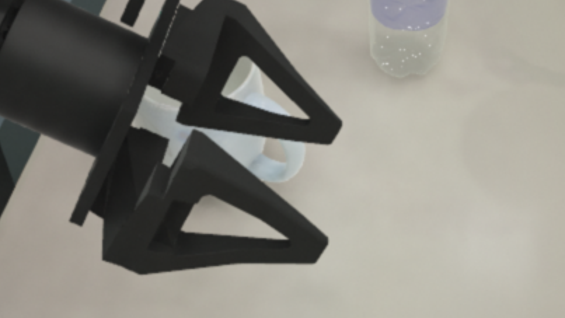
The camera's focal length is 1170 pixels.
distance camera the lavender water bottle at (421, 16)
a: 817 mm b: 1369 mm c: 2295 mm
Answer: a
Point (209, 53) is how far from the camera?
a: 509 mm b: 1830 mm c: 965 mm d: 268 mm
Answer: a
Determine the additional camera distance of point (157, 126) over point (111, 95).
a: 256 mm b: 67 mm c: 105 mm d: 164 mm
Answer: a
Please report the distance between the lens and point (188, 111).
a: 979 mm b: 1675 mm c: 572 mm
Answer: c
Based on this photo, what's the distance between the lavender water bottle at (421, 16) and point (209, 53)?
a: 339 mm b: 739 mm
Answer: a
